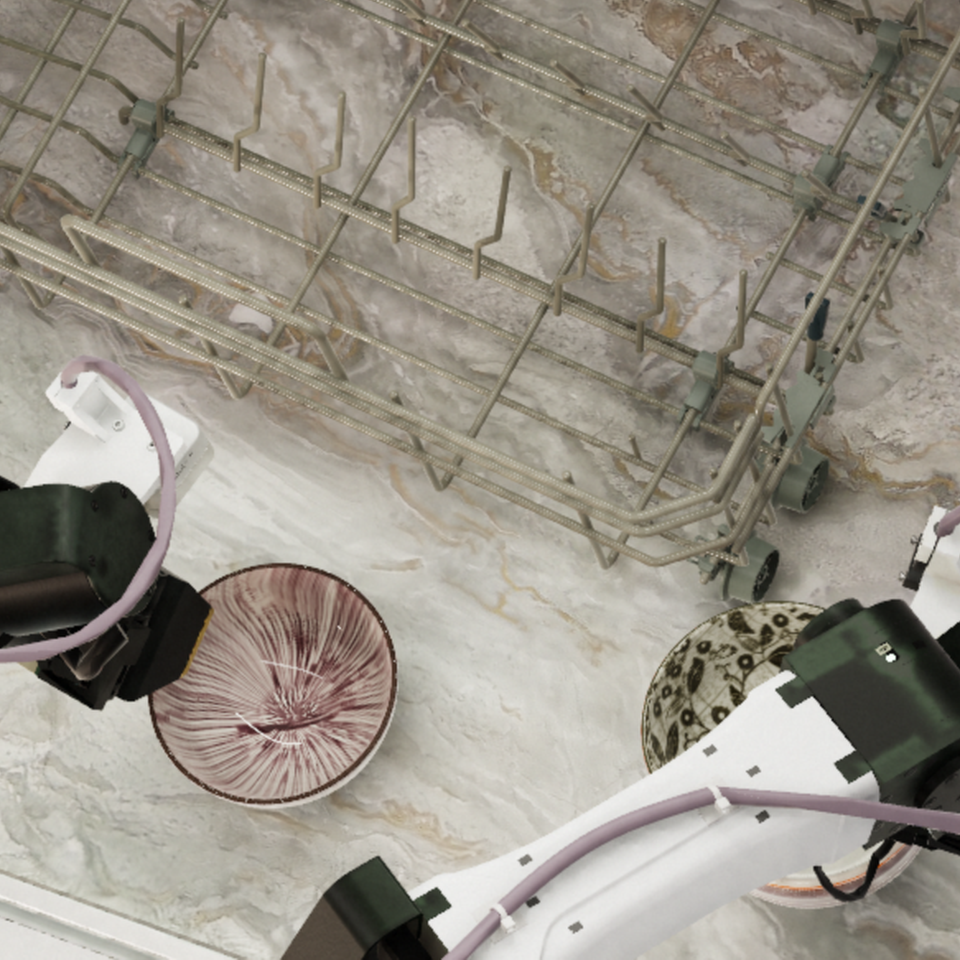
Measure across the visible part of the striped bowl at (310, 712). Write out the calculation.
Real size ≈ 11.3 cm
Edge pixels: (226, 800), (334, 574)
Size in the image = sqrt((334 - 226)^2 + (800 - 574)^2) = 250 px
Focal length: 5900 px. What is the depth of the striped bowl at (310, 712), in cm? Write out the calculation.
Distance from the camera = focal length * real size / size in the image = 5900 * 11.3 / 250 = 266.7 cm
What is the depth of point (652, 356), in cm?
274.2
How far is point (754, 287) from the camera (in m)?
2.746
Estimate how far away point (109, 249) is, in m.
2.804
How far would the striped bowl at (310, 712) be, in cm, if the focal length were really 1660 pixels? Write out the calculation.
Distance from the camera = focal length * real size / size in the image = 1660 * 11.3 / 250 = 75.0 cm
